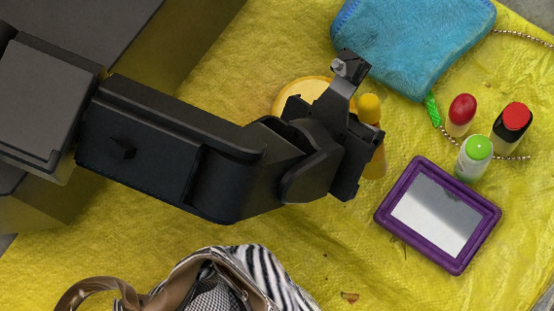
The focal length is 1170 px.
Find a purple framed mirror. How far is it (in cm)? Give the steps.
Location: (455, 208)
Edge pixels: (393, 185), (481, 245)
Apparent size = √((481 - 393)² + (245 - 185)²) = 107 px
Actual size ≈ 11.9 cm
Distance = focal length × actual size / apparent size = 1170 × 11.9 / 107 = 130.1 cm
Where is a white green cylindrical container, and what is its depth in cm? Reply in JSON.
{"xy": [468, 174], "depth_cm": 124.6}
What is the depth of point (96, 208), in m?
1.32
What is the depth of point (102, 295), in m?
1.31
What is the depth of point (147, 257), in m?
1.31
